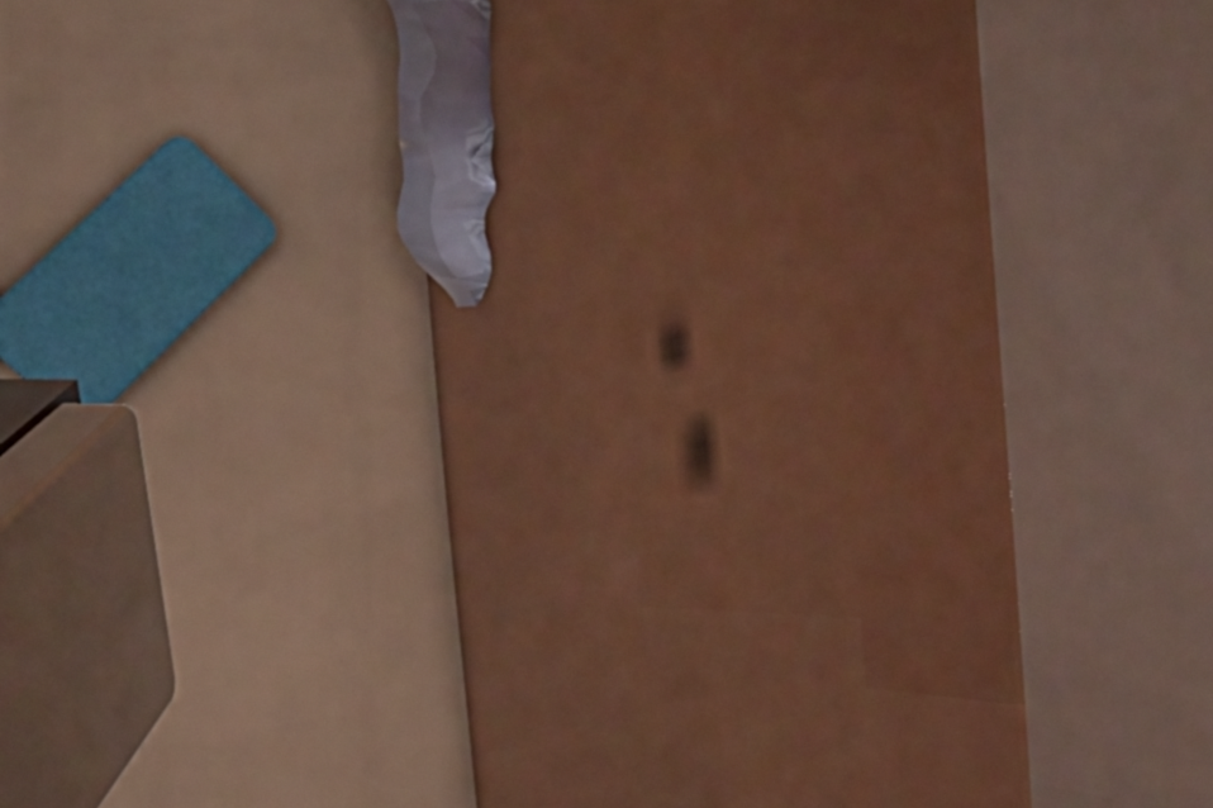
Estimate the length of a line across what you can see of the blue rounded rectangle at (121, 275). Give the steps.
Physical size ~ 5.8 cm
Opposite edges: (74, 228), (180, 334)
Apparent size = sqrt((180 - 74)**2 + (334 - 228)**2) = 150 px
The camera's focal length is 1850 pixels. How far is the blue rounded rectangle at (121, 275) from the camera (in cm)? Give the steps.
Distance from the camera = focal length * physical size / apparent size = 1850 * 5.8 / 150 = 71.5 cm
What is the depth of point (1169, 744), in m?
0.43
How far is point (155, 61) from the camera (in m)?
0.77
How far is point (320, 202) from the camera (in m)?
0.80
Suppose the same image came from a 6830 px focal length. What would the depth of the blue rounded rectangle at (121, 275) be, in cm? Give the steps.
Distance from the camera = focal length * physical size / apparent size = 6830 * 5.8 / 150 = 264.1 cm
